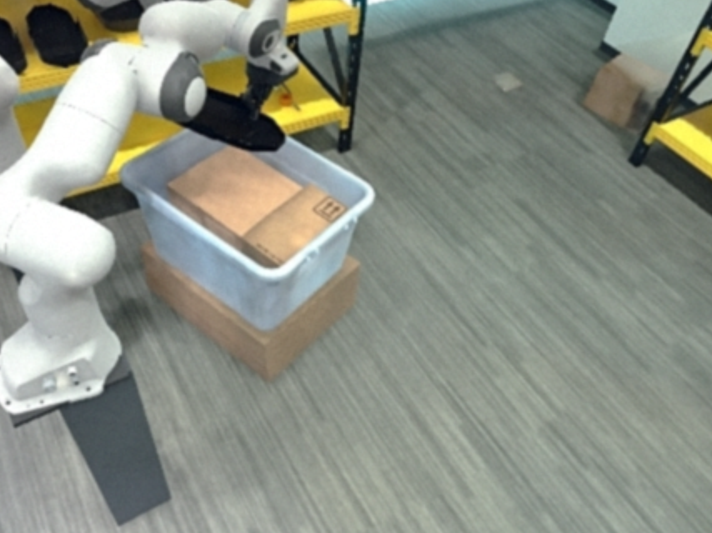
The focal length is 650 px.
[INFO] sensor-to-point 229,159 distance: 1.9 m.
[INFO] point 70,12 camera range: 2.0 m.
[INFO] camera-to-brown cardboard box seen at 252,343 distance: 1.8 m.
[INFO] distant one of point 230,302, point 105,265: Point 230,302.
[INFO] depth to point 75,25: 1.9 m.
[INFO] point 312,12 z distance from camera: 2.1 m.
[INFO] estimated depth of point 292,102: 2.5 m.
